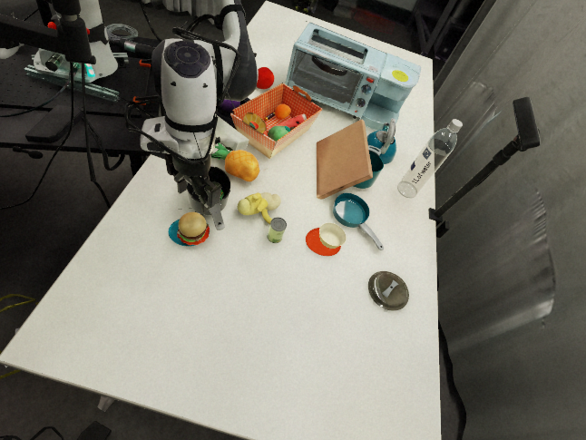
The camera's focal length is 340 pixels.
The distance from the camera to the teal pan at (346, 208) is 106.0 cm.
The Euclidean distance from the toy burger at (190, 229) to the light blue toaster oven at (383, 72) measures 84.7 cm.
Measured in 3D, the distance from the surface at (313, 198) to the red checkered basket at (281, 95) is 42.3 cm.
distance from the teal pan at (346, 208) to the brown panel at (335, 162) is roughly 15.1 cm
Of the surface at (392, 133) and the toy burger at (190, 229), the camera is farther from the surface at (392, 133).
